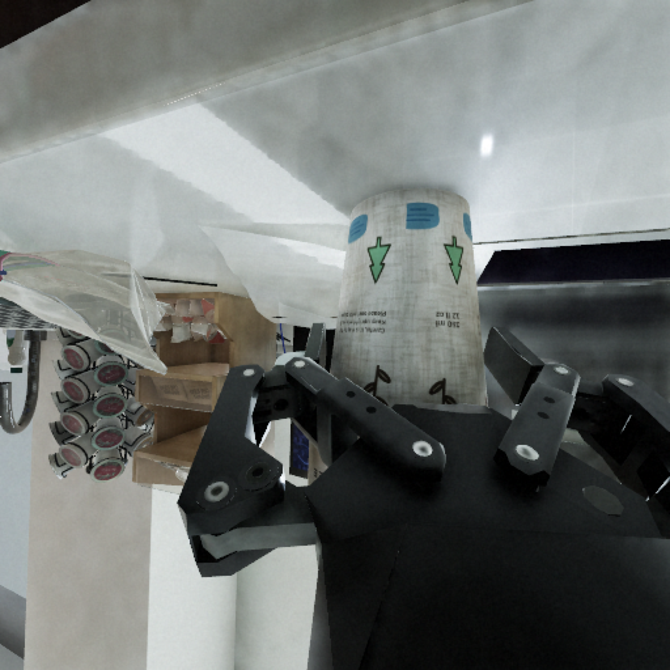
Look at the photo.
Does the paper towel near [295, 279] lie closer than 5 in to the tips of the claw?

nope

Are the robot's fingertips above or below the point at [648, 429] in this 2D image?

above

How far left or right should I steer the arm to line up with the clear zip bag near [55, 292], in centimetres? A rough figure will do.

left: 21 cm

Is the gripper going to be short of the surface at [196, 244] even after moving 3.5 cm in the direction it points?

yep

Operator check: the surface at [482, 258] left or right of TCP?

right

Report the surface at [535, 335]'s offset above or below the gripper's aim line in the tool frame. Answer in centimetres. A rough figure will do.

down: 9 cm

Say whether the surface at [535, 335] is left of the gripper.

nope

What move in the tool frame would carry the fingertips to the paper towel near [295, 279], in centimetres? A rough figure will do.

left: 9 cm, down: 2 cm, forward: 16 cm

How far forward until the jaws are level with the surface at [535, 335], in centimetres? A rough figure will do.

16 cm

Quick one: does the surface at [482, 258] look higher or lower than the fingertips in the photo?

higher

